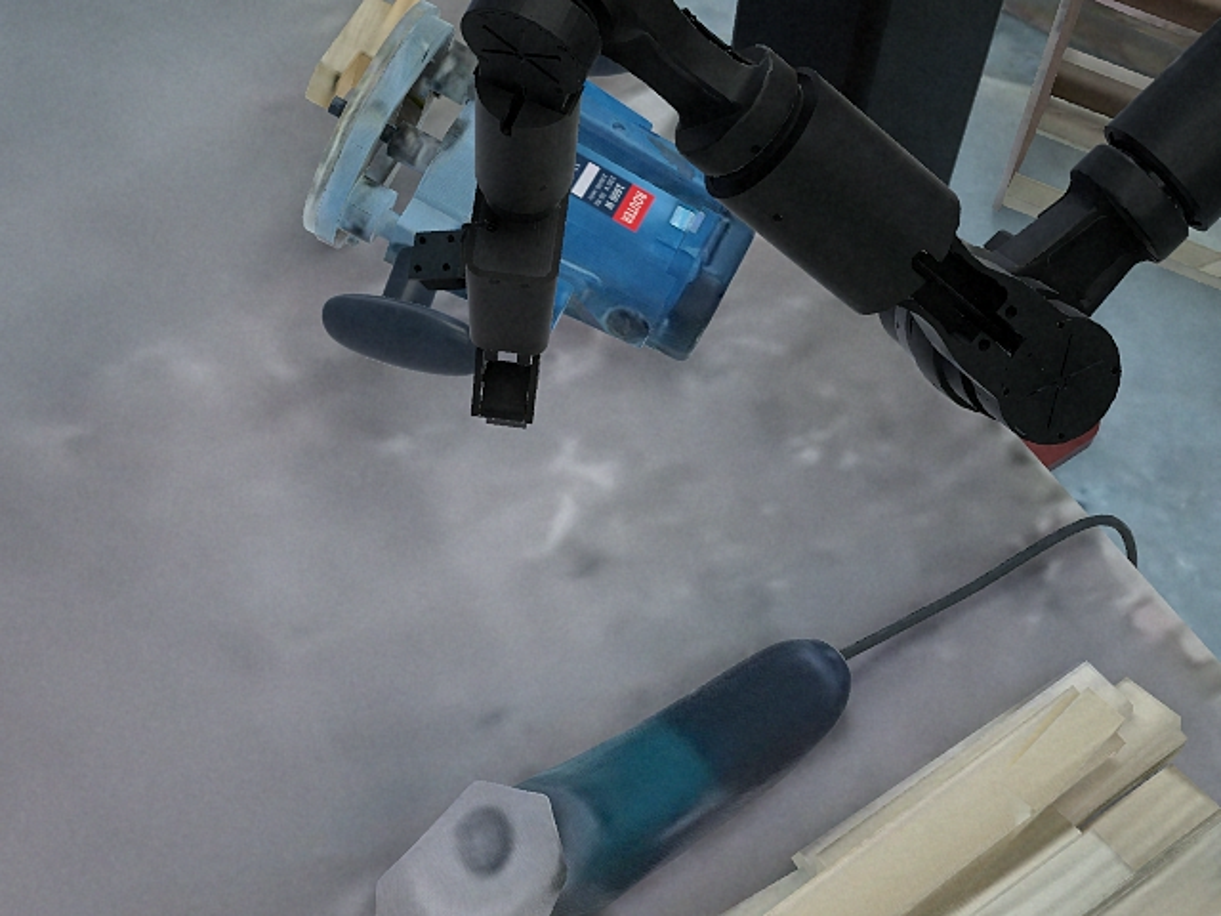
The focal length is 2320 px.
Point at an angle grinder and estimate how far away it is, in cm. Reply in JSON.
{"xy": [544, 850], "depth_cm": 120.3}
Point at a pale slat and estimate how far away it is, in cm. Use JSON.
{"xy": [931, 853], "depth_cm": 123.0}
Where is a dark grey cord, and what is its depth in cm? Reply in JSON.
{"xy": [949, 598], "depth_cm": 138.1}
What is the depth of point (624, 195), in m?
1.42
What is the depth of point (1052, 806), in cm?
126.5
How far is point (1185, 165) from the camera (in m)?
1.13
